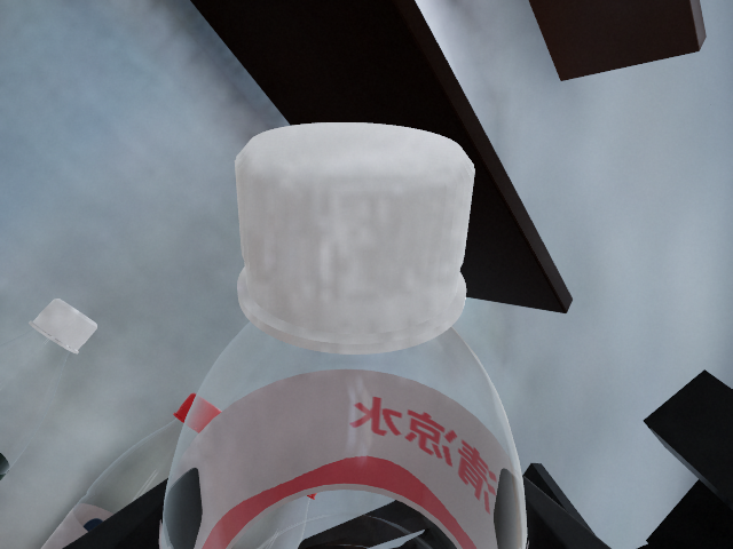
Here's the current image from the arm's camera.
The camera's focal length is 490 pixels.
Seen from the camera, which is farther off, the spot at (156, 504) or the spot at (62, 546)? Answer in a sentence.
Answer: Of the spot at (156, 504) and the spot at (62, 546), the one sitting further away is the spot at (62, 546).
Tell me how far into the scene the spot at (99, 527) sits, measured from the camera. I need it in inches. Answer in a sentence.
Answer: In this image, the depth of the spot at (99, 527) is roughly 3.0 in.
Can you measure the spot at (572, 518) to the spot at (558, 538)? I need it in inches. Answer in a sentence.
Answer: The distance of the spot at (572, 518) from the spot at (558, 538) is about 0.3 in.
Using depth, how far is the spot at (156, 504) from the spot at (99, 527)? I need it in inches. Answer in a sentence.
Answer: The spot at (99, 527) lies at a distance from the spot at (156, 504) of about 0.4 in.
